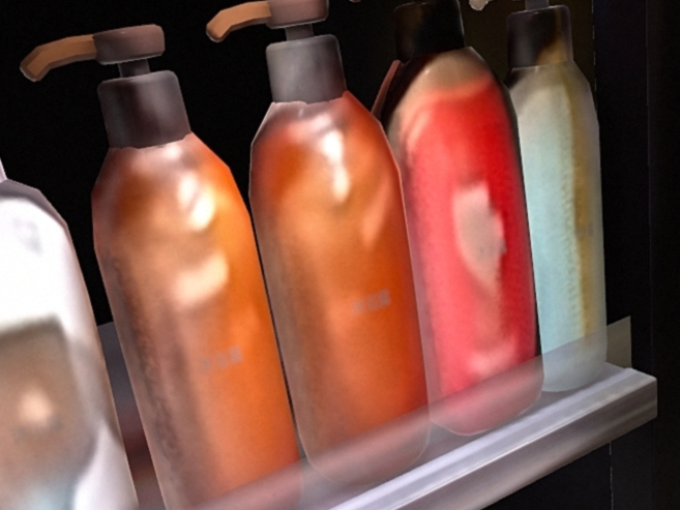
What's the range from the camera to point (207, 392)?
Estimated at 32.2 cm.
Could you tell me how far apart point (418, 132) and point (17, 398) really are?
About 20.8 cm, straight-line.
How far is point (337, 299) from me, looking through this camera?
Depth: 34.8 cm.
